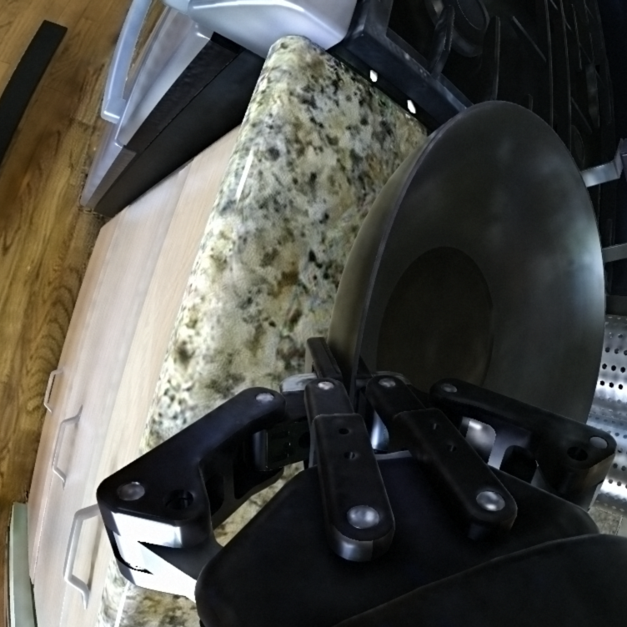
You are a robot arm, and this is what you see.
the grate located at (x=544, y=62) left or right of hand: right
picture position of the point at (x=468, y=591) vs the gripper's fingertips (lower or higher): lower
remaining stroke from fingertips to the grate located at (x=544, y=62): 0.222 m
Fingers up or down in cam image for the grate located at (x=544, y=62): up
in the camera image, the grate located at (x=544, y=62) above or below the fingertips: above
